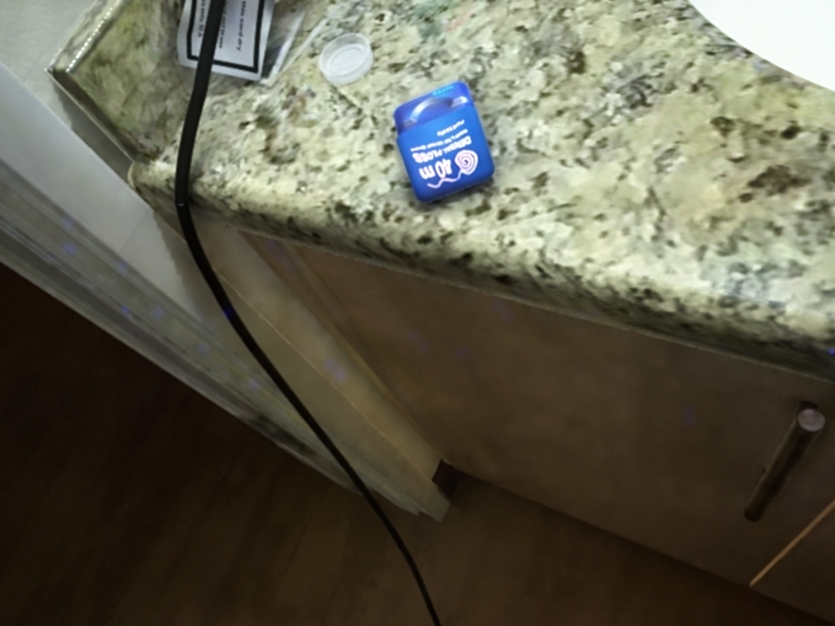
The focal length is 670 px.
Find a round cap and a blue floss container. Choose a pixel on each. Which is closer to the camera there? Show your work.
Round cap: pixel (357, 58), depth ≈ 39.2 cm
Blue floss container: pixel (439, 153), depth ≈ 31.3 cm
Depths: 31.3 < 39.2
Closer to the camera: blue floss container
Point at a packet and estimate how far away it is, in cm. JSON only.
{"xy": [226, 42], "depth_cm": 40.3}
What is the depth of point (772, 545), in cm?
62.1
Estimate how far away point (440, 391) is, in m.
0.671
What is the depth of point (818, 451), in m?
0.399
